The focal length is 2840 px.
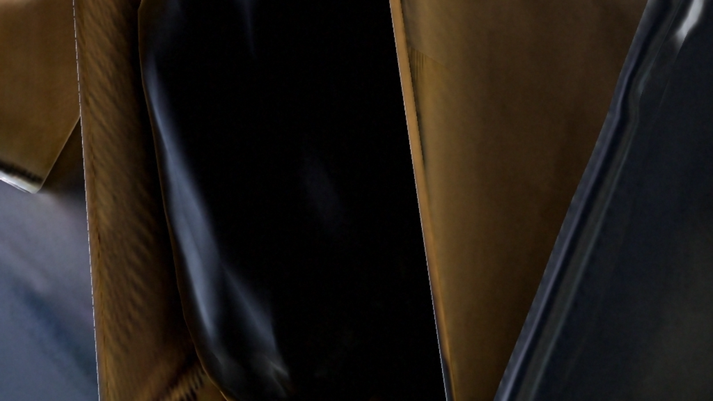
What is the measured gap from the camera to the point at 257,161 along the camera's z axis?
1.838 feet

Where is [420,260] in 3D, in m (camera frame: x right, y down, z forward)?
(0.012, 0.011, 0.535)

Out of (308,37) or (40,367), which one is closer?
(308,37)

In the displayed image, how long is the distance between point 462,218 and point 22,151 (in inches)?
9.08

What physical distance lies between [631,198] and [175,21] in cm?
12.1

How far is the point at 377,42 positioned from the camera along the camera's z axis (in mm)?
559

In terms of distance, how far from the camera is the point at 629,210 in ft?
1.66

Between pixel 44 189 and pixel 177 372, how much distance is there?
0.600 ft

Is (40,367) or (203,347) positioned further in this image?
(40,367)

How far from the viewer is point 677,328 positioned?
1.711ft

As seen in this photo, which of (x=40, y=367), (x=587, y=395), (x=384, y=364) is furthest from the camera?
(x=40, y=367)

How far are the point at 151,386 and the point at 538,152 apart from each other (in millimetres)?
92

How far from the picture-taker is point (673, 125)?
508 millimetres

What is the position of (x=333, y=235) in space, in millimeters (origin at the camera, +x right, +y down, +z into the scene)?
(-4, 7, 544)

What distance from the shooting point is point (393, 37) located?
559 millimetres

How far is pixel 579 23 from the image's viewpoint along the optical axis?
61.8 cm

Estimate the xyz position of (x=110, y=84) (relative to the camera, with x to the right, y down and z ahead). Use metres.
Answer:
(-0.051, -0.024, 0.589)

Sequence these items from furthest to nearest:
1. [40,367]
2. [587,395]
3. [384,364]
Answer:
[40,367] > [384,364] > [587,395]

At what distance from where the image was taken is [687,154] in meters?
0.51

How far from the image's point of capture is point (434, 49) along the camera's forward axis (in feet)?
1.79

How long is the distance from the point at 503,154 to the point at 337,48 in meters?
0.04

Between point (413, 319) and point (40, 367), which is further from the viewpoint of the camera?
point (40, 367)
